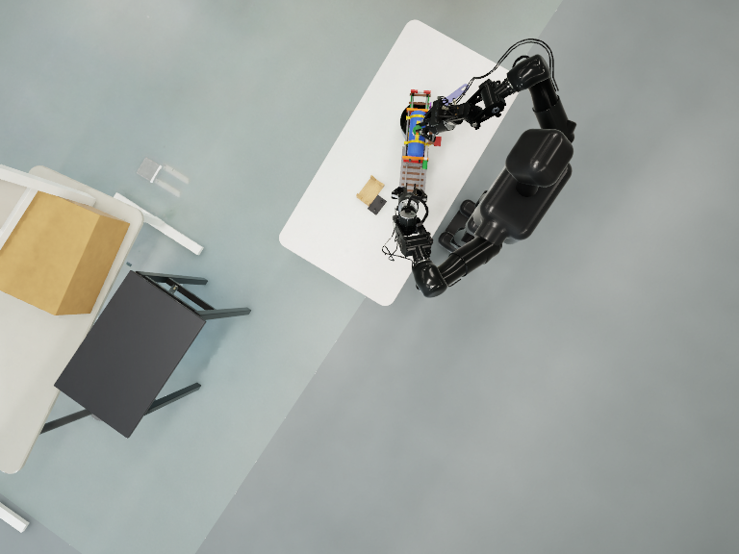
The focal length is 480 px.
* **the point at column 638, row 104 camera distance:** 2.88 m
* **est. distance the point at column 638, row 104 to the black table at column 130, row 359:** 3.09 m
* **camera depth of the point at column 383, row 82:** 2.20 m
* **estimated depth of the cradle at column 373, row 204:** 2.18 m
